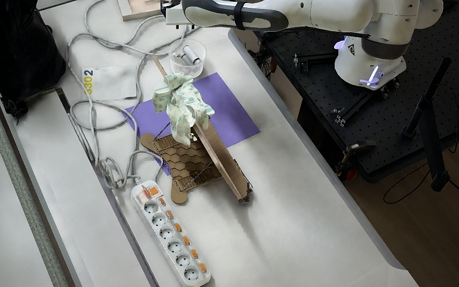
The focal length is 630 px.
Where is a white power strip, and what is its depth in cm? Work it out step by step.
Pixel: (197, 271)
Opposite edges: (155, 240), (182, 224)
Size in pixels = sqrt((182 - 155)^2 + (240 - 224)^2) = 31 px
Actual size ≈ 7.9 cm
Depth = focal length * actual size / size in pixels = 630 * 7.9 / 31 = 160.5 cm
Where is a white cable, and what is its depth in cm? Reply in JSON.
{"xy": [137, 82], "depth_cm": 190.9}
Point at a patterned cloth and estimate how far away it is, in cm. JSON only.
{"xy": [189, 102], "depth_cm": 154.9}
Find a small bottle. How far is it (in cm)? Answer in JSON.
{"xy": [190, 52], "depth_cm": 192.4}
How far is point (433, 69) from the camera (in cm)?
200.9
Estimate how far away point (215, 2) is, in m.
1.381
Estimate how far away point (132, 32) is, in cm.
204.7
